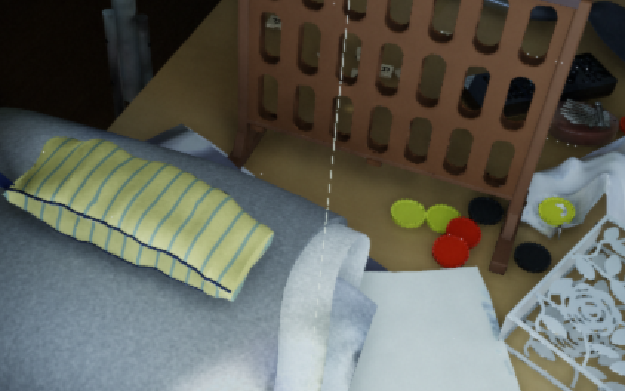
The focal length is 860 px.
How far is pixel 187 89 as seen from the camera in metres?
0.899

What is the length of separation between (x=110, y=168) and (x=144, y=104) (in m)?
0.290

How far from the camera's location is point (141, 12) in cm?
229.0

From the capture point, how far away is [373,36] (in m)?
0.684

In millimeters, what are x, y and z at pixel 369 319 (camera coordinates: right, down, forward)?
(43, 93, 652)

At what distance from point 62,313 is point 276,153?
316mm

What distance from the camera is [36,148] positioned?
691 mm

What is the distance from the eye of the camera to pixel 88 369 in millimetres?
556

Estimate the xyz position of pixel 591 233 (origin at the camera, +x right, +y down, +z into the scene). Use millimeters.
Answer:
(234, 32, 738)

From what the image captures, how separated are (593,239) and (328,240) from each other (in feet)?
0.842

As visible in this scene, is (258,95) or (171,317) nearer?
(171,317)

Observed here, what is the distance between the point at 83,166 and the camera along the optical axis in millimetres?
598

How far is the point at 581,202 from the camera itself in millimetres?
793

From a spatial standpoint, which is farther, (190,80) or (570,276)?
(190,80)

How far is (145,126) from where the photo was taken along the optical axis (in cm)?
85.4

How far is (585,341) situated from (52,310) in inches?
15.52

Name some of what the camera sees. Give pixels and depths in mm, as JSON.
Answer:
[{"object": "black disc", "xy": [492, 214], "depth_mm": 793}, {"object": "pencil case", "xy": [200, 215], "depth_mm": 584}, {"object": "red disc", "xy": [455, 246], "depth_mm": 755}, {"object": "white crumpled cloth", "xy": [610, 163], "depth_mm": 801}]

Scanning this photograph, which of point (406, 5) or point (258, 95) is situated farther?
point (406, 5)
